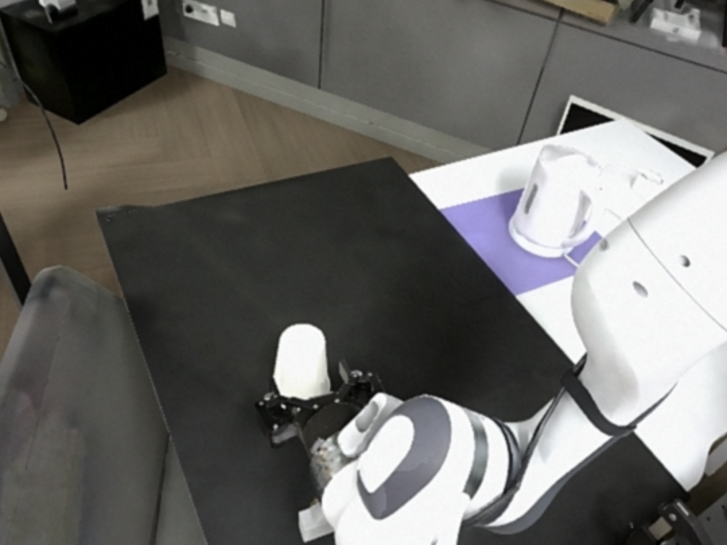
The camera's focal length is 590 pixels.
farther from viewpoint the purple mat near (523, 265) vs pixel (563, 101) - pixel (563, 101)
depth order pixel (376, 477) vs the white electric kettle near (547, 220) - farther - the white electric kettle near (547, 220)
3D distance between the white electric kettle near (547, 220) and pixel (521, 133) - 1.38 meters
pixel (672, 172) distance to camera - 1.41 meters
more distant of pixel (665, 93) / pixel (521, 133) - pixel (521, 133)
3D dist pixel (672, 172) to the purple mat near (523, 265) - 0.60 meters
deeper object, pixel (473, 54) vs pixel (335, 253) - pixel (473, 54)
